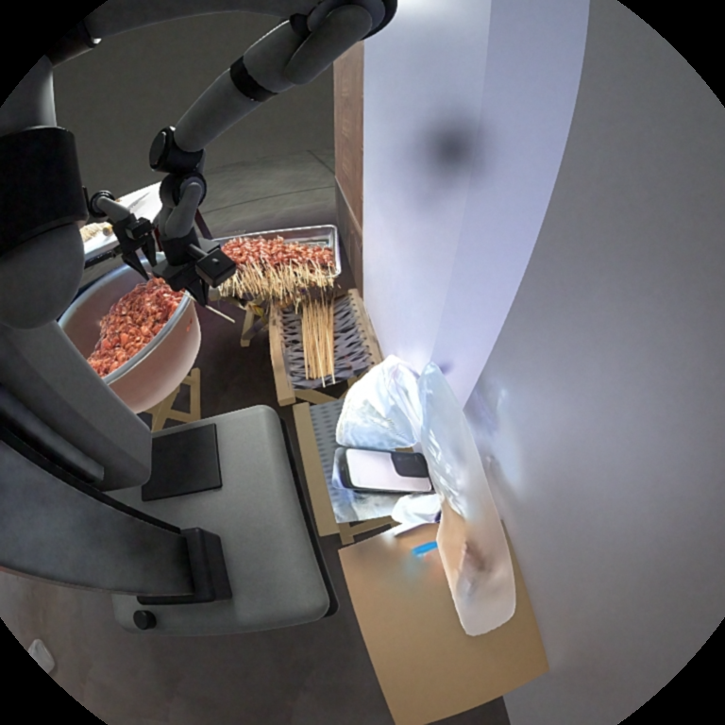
the silver metal bowl @ (162, 373) / the brown carton @ (403, 559) distance:
0.573 m.
the white plastic bag @ (385, 399) / the translucent bag @ (452, 448) distance:
0.171 m.
the white phone @ (345, 475) / pixel (380, 538) distance:
0.130 m.
pixel (396, 629) / pixel (244, 413) distance:
0.512 m.
pixel (285, 592) / pixel (195, 508) distance:
0.235 m.
pixel (190, 229) / pixel (494, 669) distance:
0.776 m.
relative depth the white phone @ (345, 475) wrt the brown carton @ (403, 559):
0.116 m.
